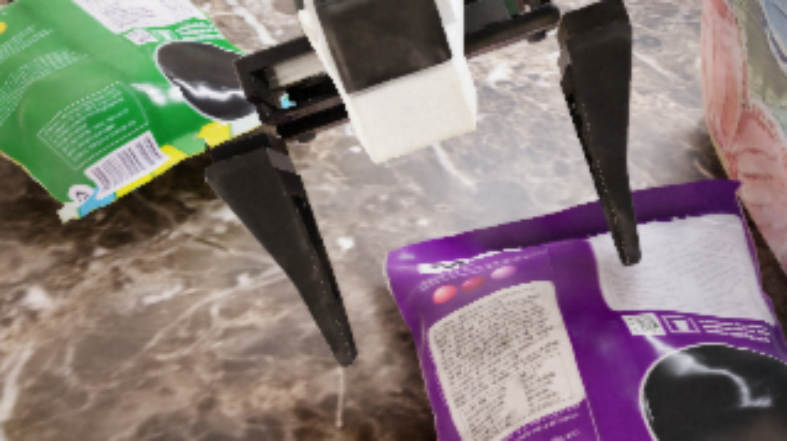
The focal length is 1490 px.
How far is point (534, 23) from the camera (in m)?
0.453
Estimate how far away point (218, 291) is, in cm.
55.6
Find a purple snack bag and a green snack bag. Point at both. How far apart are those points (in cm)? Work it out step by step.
Purple snack bag: pixel (694, 388), depth ≈ 45.4 cm
Green snack bag: pixel (104, 87), depth ≈ 57.8 cm
Offset across the image ≈ 23.2 cm
Depth offset = 57.8 − 45.4 = 12.4 cm
Straight-line distance = √(offset across the image² + depth offset²) = √(23.2² + 12.4²) = 26.3 cm
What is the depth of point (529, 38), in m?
0.462
